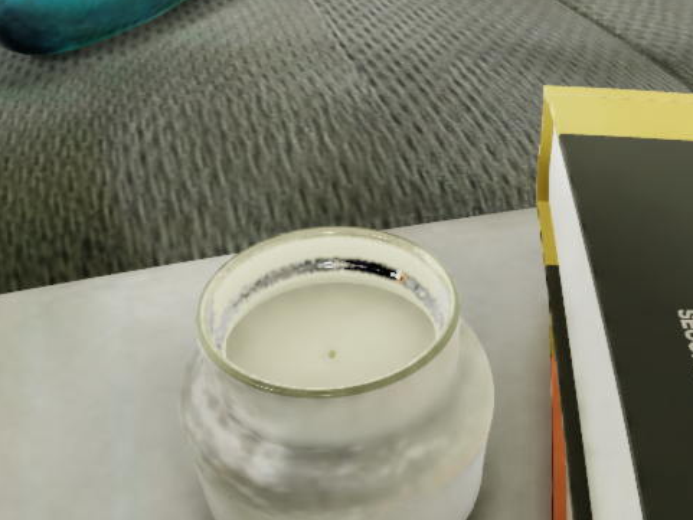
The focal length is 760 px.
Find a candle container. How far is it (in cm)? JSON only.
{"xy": [345, 471], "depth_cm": 15.6}
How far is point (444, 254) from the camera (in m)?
0.29
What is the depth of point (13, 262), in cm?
37.0
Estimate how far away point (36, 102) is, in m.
0.45
